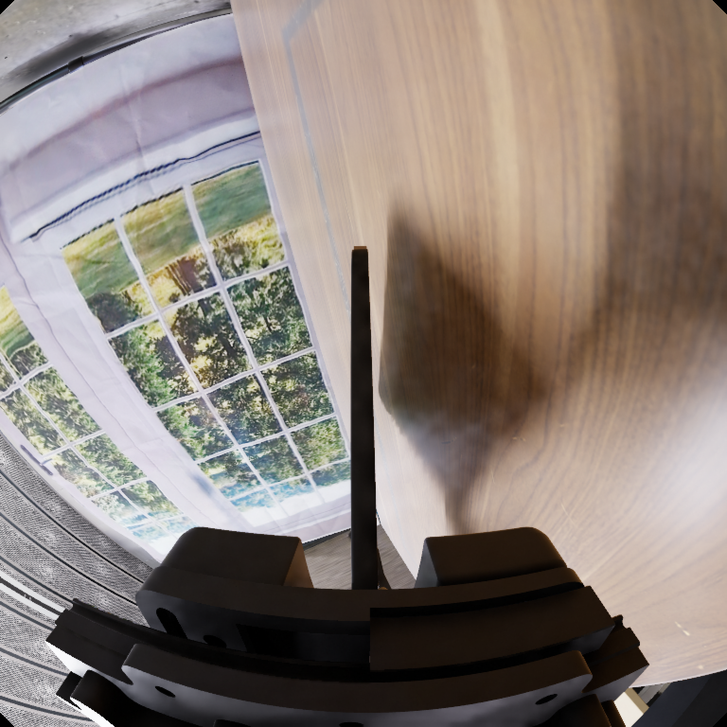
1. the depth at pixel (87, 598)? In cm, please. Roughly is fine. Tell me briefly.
Depth: 107 centimetres.
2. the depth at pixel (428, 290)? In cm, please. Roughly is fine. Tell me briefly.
Depth: 23 centimetres.
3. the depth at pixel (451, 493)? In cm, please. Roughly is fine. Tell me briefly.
Depth: 34 centimetres.
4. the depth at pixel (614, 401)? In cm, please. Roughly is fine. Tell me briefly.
Depth: 12 centimetres.
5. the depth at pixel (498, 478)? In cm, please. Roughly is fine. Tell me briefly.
Depth: 23 centimetres.
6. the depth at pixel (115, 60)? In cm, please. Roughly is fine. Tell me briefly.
Depth: 30 centimetres.
